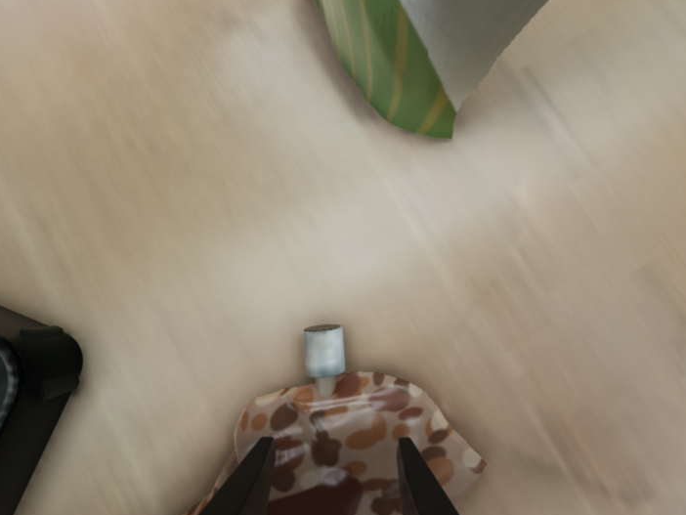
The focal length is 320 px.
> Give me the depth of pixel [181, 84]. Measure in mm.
Estimated at 183 mm.
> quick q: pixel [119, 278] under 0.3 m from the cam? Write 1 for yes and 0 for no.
1
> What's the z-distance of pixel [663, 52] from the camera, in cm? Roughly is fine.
It's roughly 17 cm from the lens.
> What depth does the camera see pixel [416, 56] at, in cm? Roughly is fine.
It's roughly 12 cm from the lens.
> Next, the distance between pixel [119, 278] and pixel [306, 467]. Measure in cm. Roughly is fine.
I get 13 cm.
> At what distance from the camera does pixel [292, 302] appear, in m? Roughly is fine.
The camera is 0.17 m from pixel [292, 302].
